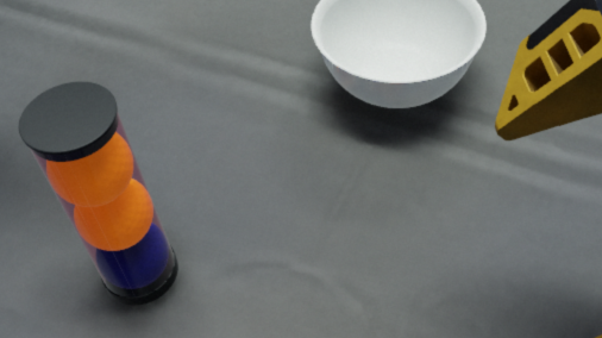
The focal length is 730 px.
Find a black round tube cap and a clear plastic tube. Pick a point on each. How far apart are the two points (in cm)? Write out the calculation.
Black round tube cap: at (71, 116), depth ≈ 31.4 cm
Clear plastic tube: at (148, 260), depth ≈ 37.9 cm
Gap across the image ≈ 7.5 cm
Depth gap = 37.9 − 31.4 = 6.5 cm
Total distance = √(gap across the image² + depth gap²) = √(7.5² + 6.5²) = 9.9 cm
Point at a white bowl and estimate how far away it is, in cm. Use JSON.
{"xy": [381, 17], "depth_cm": 52.2}
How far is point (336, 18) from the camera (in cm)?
50.3
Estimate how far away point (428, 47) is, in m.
0.516
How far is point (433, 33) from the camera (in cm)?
51.5
